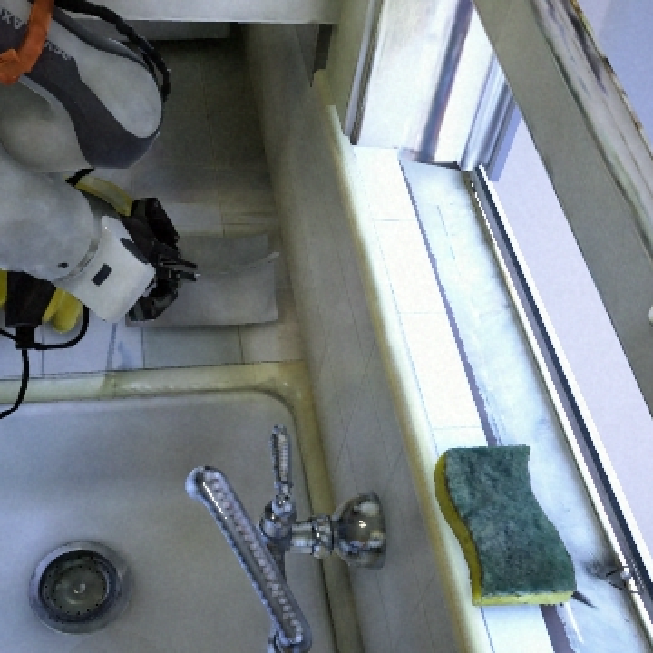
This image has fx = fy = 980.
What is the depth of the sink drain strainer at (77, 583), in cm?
107.0
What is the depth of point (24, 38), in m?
0.694
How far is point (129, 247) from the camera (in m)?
0.879
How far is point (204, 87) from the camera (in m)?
1.402
